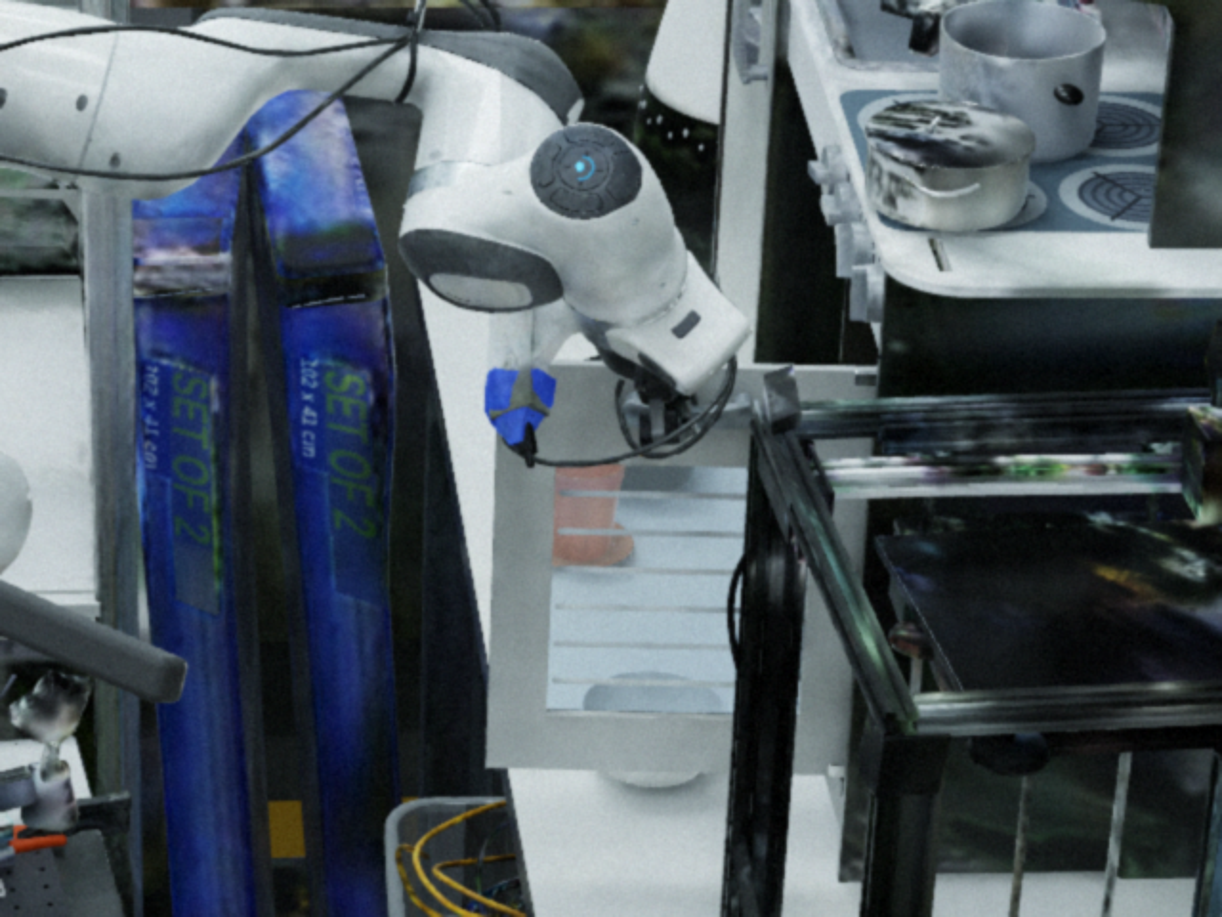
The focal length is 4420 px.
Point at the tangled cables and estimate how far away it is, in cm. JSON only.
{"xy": [514, 902], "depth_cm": 374.7}
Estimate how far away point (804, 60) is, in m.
3.553
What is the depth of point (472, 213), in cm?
284.8
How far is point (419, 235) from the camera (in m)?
2.866
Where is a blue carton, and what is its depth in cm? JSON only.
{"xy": [312, 390], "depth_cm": 397.3}
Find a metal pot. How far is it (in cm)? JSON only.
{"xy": [980, 148], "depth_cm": 309.7}
